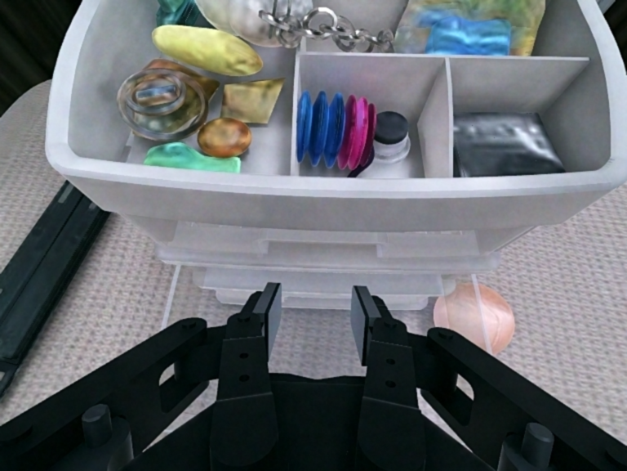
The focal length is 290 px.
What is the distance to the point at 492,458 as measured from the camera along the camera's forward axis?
78 millimetres

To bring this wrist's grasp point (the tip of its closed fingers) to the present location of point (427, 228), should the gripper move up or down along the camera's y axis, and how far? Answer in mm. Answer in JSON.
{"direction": "up", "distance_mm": 39}

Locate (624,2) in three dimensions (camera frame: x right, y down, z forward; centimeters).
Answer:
(68.1, -51.1, 63.6)

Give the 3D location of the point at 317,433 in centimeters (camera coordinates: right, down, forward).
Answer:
(0.1, 4.3, 6.3)

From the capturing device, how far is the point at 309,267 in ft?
0.56

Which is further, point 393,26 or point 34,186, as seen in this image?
point 34,186

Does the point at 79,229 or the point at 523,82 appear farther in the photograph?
the point at 79,229

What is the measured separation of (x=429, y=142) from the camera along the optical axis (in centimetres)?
12.6

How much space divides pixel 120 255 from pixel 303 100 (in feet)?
1.00

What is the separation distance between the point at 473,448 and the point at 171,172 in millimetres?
131

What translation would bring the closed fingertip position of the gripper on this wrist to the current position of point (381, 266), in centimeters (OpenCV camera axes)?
(3.9, -1.8, 2.4)

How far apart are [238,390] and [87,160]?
100mm

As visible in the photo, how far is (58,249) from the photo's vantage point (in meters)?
0.30

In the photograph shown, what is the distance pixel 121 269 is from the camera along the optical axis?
0.31m

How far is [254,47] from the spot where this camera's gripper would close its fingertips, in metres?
0.15

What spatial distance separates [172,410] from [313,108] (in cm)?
11.5

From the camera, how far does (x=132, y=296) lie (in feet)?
0.98

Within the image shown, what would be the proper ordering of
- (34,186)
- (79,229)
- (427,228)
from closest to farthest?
(427,228), (79,229), (34,186)

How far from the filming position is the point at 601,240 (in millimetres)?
322

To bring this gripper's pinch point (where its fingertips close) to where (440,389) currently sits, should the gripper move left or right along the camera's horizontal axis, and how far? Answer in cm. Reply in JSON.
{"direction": "right", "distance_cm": 4.2}

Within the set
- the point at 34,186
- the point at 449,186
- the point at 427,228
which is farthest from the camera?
the point at 34,186

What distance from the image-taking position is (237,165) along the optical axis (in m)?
0.12

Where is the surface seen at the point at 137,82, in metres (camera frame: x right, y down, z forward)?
(-0.074, -0.064, 0.121)

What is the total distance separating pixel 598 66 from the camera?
109 mm

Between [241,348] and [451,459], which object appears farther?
[241,348]

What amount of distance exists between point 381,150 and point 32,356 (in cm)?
36.3

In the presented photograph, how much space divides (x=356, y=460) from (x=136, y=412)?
6.1 centimetres
